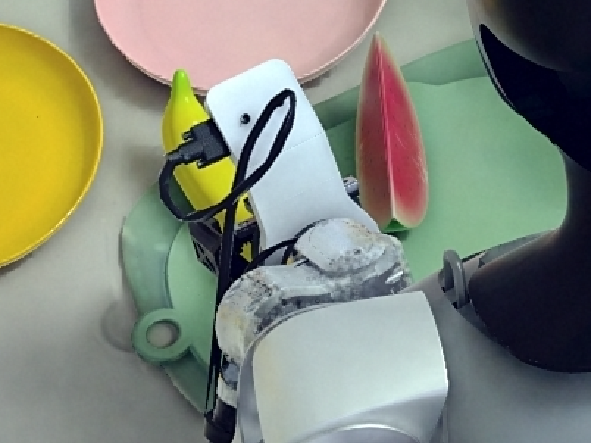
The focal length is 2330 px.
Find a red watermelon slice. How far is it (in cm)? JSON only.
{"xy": [385, 164], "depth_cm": 134.6}
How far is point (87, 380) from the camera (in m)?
1.366
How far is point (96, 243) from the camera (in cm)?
141.8
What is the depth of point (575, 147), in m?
0.980
